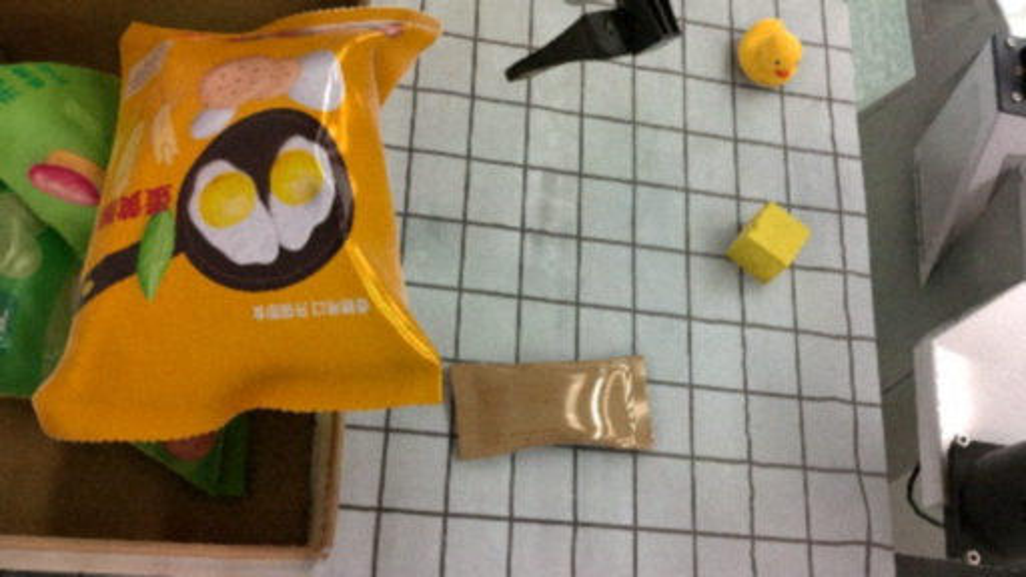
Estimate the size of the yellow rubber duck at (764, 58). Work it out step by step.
Actual size ≈ 4.2 cm
Opposite edges: (747, 75), (789, 34)
Apparent size = √((789 − 747)² + (75 − 34)²) = 59 px
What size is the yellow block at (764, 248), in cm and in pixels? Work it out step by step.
Actual size ≈ 4.9 cm
Opposite edges: (747, 271), (790, 214)
Apparent size = √((790 − 747)² + (271 − 214)²) = 71 px
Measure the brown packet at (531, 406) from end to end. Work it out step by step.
Actual size ≈ 12.4 cm
Opposite edges: (455, 412), (646, 399)
Apparent size = √((646 − 455)² + (412 − 399)²) = 191 px
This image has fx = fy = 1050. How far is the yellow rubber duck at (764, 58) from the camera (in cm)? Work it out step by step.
Depth = focal length × actual size ÷ apparent size = 1050 × 4.2 ÷ 59 = 74.7 cm
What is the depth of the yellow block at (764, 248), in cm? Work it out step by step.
Depth = focal length × actual size ÷ apparent size = 1050 × 4.9 ÷ 71 = 72.5 cm
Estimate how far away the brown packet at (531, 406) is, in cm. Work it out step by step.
Depth = focal length × actual size ÷ apparent size = 1050 × 12.4 ÷ 191 = 68.2 cm
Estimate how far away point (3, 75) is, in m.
0.507
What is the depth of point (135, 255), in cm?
42.9
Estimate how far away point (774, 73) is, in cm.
77.6
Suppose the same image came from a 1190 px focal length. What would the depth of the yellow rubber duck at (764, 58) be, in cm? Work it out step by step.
Depth = focal length × actual size ÷ apparent size = 1190 × 4.2 ÷ 59 = 84.7 cm
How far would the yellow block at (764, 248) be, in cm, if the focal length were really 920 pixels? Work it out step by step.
Depth = focal length × actual size ÷ apparent size = 920 × 4.9 ÷ 71 = 63.5 cm
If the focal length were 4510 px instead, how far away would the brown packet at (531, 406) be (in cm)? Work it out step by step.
Depth = focal length × actual size ÷ apparent size = 4510 × 12.4 ÷ 191 = 292.8 cm
